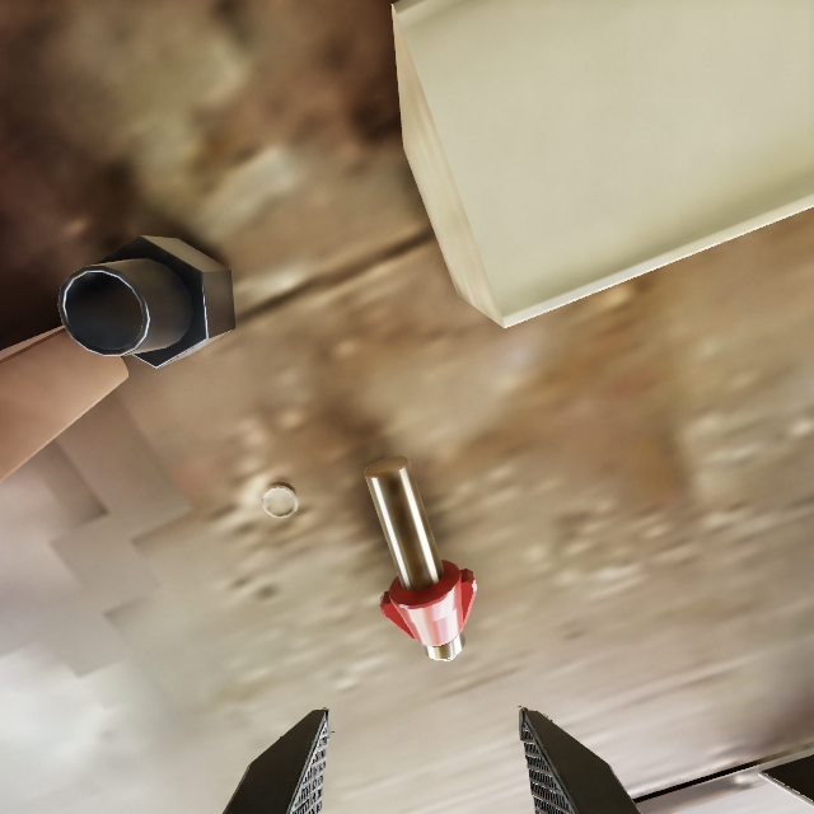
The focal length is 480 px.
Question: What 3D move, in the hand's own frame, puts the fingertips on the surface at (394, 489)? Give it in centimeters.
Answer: 0.4 left / 3.1 up / 2.9 forward

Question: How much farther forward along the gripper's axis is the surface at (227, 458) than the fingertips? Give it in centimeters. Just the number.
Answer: 4.2

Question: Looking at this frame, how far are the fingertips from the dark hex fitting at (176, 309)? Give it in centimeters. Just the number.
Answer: 8.4

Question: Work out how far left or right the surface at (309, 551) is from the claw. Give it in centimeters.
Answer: 2.7 left

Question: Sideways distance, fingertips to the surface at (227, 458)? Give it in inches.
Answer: 1.8 left

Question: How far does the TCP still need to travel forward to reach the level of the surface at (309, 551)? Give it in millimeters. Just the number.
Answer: 44

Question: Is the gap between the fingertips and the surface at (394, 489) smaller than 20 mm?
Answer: No

